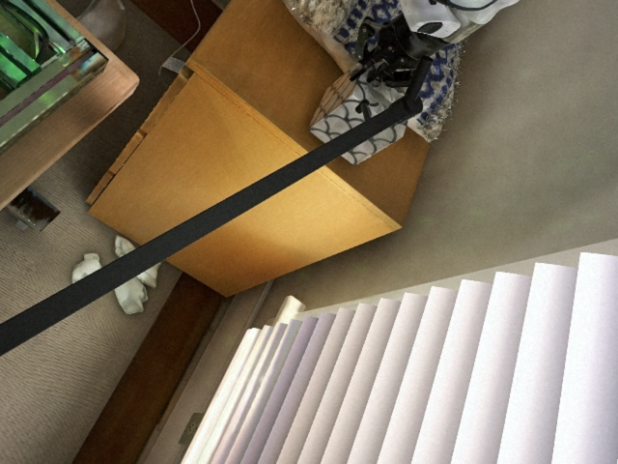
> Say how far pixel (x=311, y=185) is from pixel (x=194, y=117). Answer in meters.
0.245
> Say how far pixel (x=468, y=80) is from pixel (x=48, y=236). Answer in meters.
1.136
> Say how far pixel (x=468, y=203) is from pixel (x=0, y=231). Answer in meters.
1.112
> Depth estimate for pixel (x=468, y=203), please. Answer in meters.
0.932
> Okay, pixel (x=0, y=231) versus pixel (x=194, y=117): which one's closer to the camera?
pixel (x=194, y=117)
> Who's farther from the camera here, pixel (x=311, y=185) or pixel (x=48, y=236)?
pixel (x=48, y=236)
